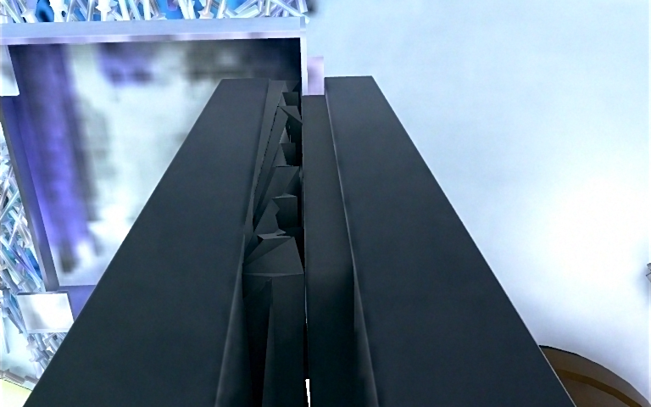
What distance is the spot at pixel x=626, y=216 from the camera at? (in metres) Number only. 0.180
The spot at pixel x=153, y=175: less than 0.05m from camera? Answer yes or no. No.
The spot at pixel x=472, y=218 — depth? (in metres) Number only. 0.189
